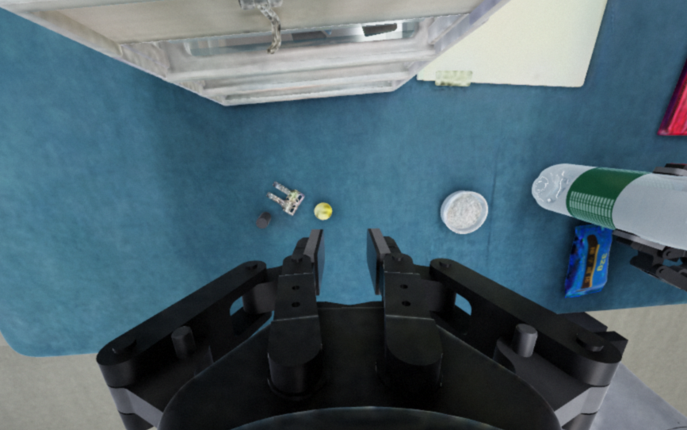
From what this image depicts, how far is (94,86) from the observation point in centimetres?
30.4

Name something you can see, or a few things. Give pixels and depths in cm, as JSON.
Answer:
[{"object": "clear water bottle", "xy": [645, 205], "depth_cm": 25.1}, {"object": "blue snack packet", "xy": [591, 245], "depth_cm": 40.2}]

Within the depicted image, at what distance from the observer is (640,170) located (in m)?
0.399

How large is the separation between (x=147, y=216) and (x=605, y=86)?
0.616m

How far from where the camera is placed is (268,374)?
59 millimetres

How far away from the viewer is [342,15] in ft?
0.467

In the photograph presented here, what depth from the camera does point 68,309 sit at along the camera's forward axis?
1.216ft

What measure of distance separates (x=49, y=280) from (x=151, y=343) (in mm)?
467

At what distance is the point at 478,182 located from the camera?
0.380m

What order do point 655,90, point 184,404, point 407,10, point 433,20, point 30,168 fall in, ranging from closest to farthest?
point 184,404 < point 407,10 < point 433,20 < point 30,168 < point 655,90

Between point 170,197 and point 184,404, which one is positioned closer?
point 184,404

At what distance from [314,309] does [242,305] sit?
14.62 inches

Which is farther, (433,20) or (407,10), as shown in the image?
(433,20)

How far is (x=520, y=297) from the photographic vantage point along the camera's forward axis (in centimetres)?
8.8

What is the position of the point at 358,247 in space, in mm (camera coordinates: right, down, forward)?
(21, 49, 389)

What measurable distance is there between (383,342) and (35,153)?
1.534 ft

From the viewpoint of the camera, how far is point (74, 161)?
32.2cm

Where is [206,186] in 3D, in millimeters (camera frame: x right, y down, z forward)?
(-180, -35, 345)
